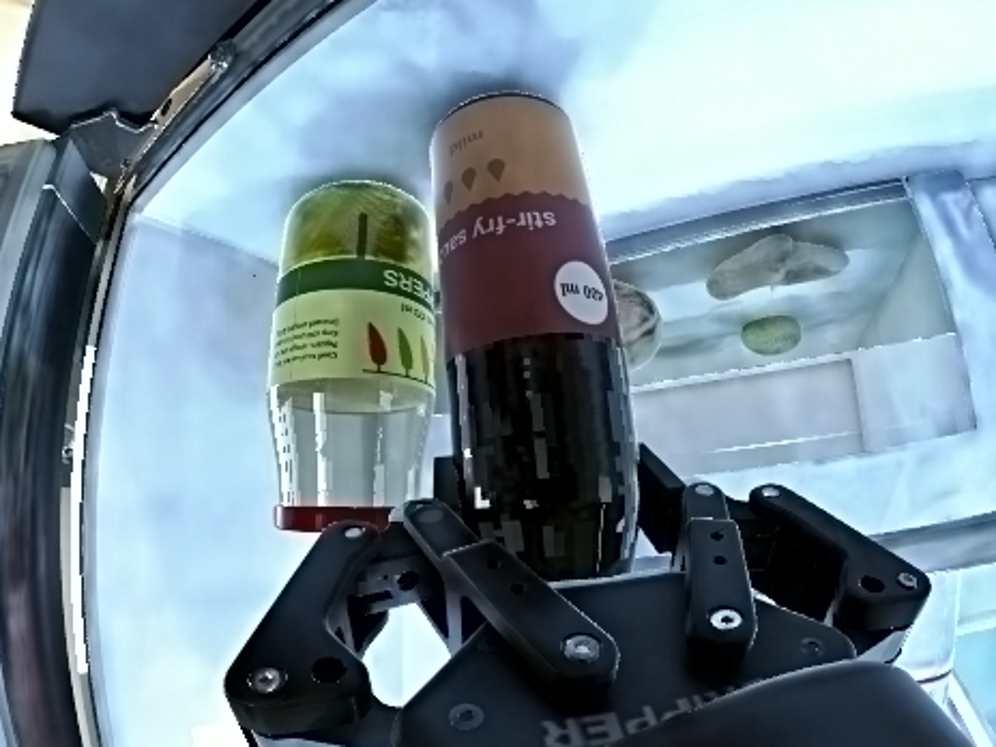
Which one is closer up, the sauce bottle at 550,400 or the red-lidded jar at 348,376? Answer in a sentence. Of the two, the sauce bottle at 550,400 and the red-lidded jar at 348,376, the one nearest the camera is the sauce bottle.
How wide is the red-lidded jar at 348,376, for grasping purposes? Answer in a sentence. For the red-lidded jar at 348,376, the width is 7 cm.
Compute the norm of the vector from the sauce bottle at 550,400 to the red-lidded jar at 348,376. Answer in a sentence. The estimated distance from the red-lidded jar at 348,376 to the sauce bottle at 550,400 is 9 cm.
